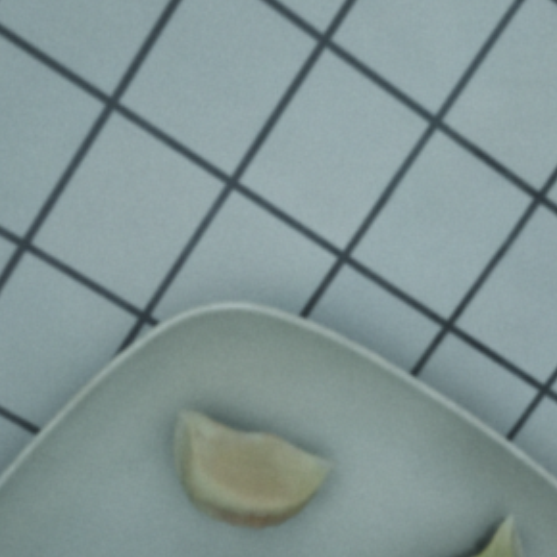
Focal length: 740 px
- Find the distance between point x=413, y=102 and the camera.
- Around 21.1 cm
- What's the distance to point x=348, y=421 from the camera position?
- Around 22.1 cm
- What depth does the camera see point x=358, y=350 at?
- Around 19.9 cm
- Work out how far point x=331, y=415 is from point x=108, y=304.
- Around 7.4 cm
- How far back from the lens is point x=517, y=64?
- Around 21.1 cm
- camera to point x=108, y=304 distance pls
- Around 21.7 cm
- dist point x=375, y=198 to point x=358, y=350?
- Around 4.7 cm
